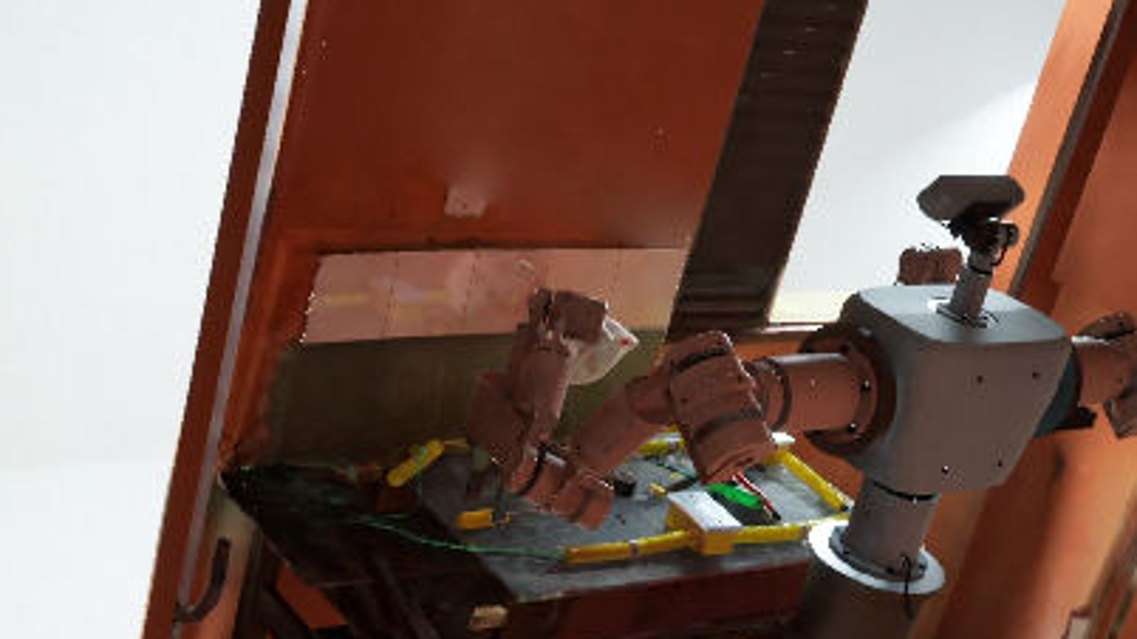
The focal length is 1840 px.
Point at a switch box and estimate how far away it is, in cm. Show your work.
Pixel: (722, 535)
Endpoints: (672, 492), (729, 549)
Apparent size = sqrt((729 - 672)^2 + (549 - 492)^2) = 81 px
Actual size ≈ 12.5 cm
Distance = focal length * actual size / apparent size = 1840 * 12.5 / 81 = 284.0 cm
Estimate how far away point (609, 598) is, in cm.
267.7
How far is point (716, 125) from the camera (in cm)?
319.3
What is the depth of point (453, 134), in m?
2.913
